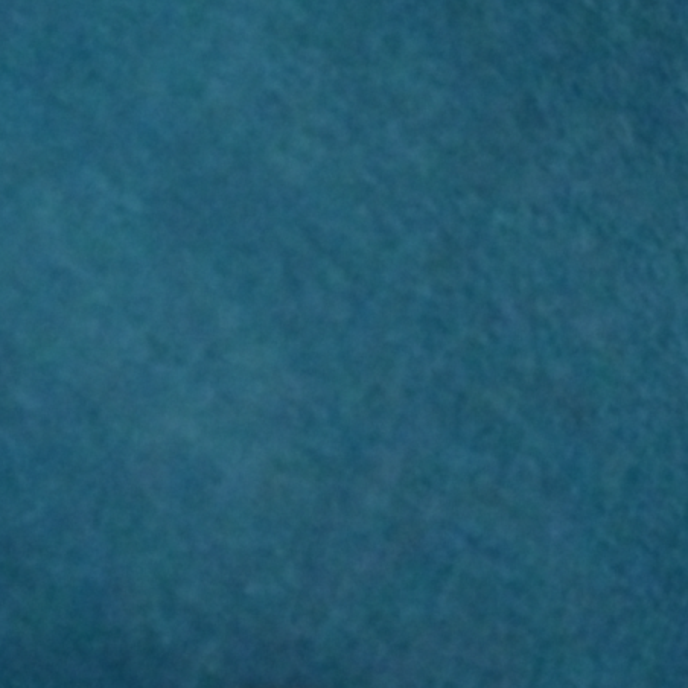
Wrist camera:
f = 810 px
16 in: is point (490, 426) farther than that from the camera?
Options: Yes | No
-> No
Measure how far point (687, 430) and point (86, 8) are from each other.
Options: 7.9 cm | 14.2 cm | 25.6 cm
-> 25.6 cm
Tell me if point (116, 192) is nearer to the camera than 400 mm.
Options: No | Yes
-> Yes
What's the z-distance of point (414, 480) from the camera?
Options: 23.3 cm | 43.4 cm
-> 23.3 cm
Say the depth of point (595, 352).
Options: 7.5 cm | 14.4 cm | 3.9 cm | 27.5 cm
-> 27.5 cm
